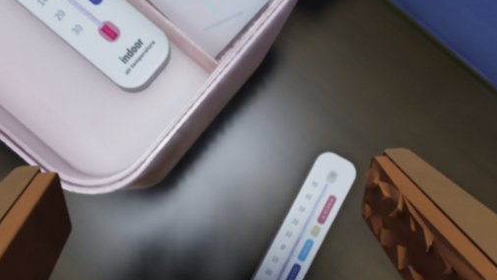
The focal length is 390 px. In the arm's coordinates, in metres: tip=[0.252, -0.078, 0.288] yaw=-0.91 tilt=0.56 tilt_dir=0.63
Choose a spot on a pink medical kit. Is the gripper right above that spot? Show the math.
Pink medical kit: at (93, 189)
Spot straight below the gripper: (202, 196)
Gap right in the picture ≈ -0.043 m
Gap up in the picture ≈ 0.004 m
Picture right, in the arm's axes = (cos(yaw), sin(yaw)) = (cos(-0.91), sin(-0.91)) = (0.614, -0.790)
Picture up, in the arm's axes = (-sin(yaw), cos(yaw)) = (0.790, 0.614)
Move = gap right × picture right + gap up × picture up = -0.043 × (0.614, -0.790) + 0.004 × (0.790, 0.614) = (-0.023, 0.036) m
New position = tip + move = (0.252, -0.078) + (-0.023, 0.036) = (0.229, -0.042) m
Distance to move = √((-0.023)² + 0.036²) = 0.043 m
Lined up (within 0.02 m)? 0.043 ≥ 0.02, so no
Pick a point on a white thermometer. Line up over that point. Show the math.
White thermometer: at (288, 251)
Spot straight below the gripper: (202, 196)
Gap right in the picture ≈ 0.059 m
Gap up in the picture ≈ -0.042 m
Picture right, in the arm's axes = (cos(yaw), sin(yaw)) = (cos(-0.91), sin(-0.91)) = (0.614, -0.790)
Picture up, in the arm's axes = (-sin(yaw), cos(yaw)) = (0.790, 0.614)
Move = gap right × picture right + gap up × picture up = 0.059 × (0.614, -0.790) + (-0.042) × (0.790, 0.614) = (0.003, -0.072) m
New position = tip + move = (0.252, -0.078) + (0.003, -0.072) = (0.255, -0.150) m
Distance to move = √(0.003² + (-0.072)²) = 0.072 m
Already lined up (within 0.02 m)? 0.072 ≥ 0.02, so no
